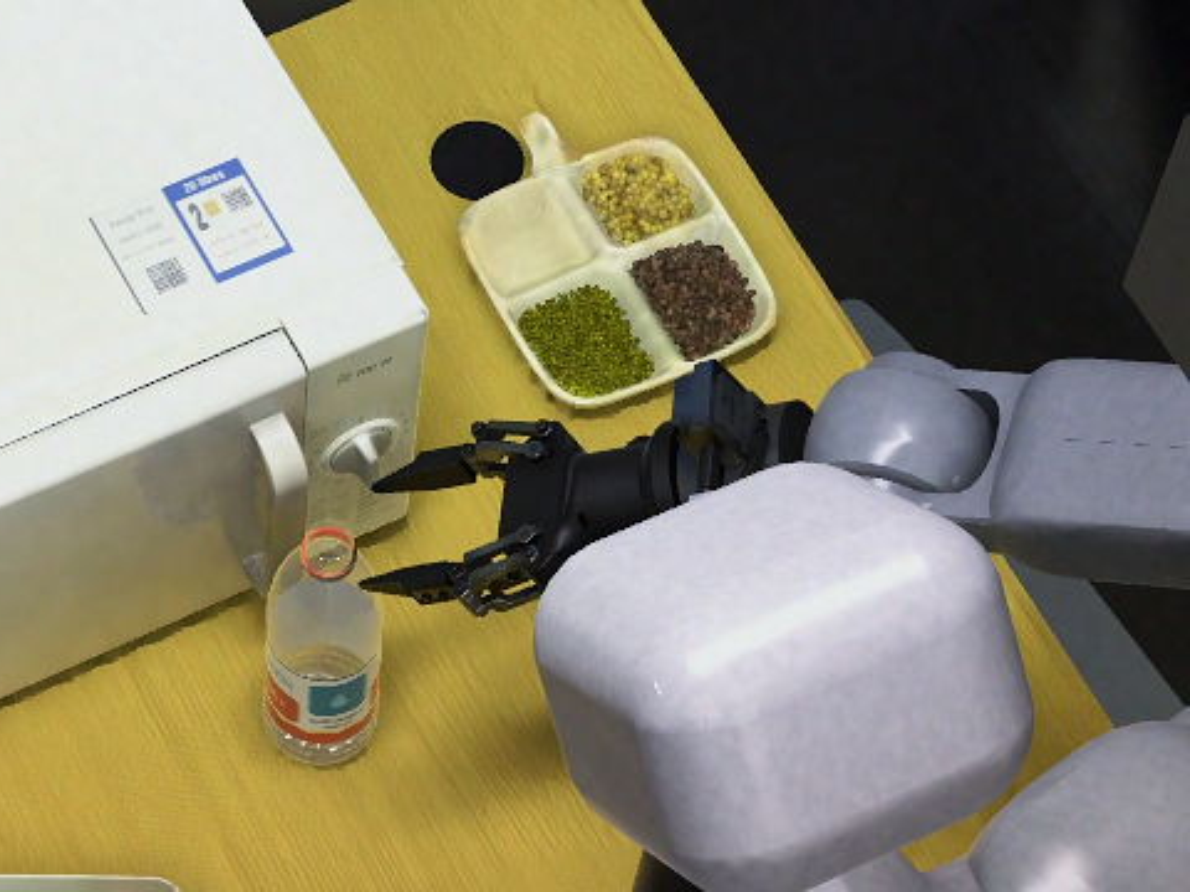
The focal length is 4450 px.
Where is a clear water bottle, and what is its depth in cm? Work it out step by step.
Position in the image: (308, 595)
Edge pixels: (265, 639), (381, 643)
Size in the image = sqrt((381 - 265)**2 + (643 - 639)**2) = 116 px
Real size ~ 6.5 cm
Distance = focal length * real size / size in the image = 4450 * 6.5 / 116 = 249.4 cm
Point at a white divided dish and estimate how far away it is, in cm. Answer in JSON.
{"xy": [536, 214], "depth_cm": 278.7}
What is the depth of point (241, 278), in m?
2.46
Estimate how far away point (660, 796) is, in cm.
157.1
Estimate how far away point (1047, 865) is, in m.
1.90
